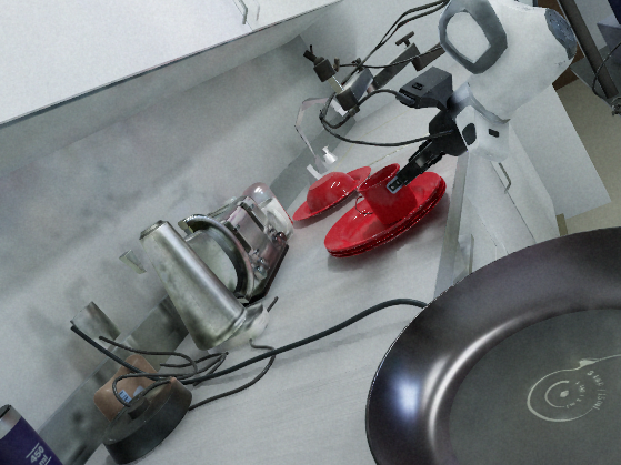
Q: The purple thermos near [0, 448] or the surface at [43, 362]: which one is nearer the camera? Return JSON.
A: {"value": "purple thermos near [0, 448]"}
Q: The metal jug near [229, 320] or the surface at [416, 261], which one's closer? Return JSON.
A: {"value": "surface at [416, 261]"}
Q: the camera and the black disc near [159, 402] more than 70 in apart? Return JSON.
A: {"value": false}
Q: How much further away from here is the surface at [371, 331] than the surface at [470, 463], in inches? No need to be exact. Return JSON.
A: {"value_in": 11}
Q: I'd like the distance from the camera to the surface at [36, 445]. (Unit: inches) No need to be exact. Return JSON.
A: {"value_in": 29}
